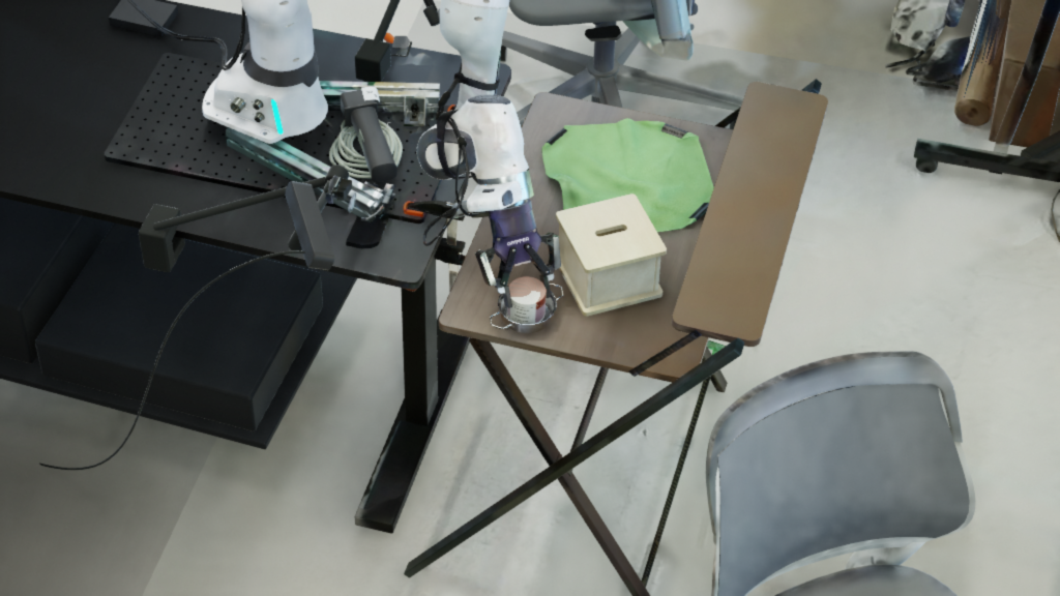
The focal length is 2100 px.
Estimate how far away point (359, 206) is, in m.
3.651
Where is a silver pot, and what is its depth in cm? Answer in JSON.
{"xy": [524, 328], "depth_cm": 352.5}
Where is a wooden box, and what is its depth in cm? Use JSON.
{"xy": [599, 244], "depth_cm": 353.0}
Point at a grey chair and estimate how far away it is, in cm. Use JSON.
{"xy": [830, 451], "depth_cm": 328.4}
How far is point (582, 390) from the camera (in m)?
4.386
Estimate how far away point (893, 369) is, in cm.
324.8
